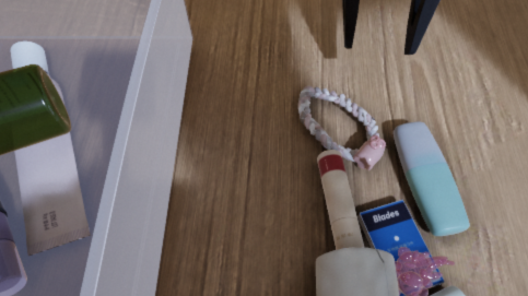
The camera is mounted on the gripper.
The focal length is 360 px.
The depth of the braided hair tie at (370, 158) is 0.220 meters.
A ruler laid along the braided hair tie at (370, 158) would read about 0.070 meters.
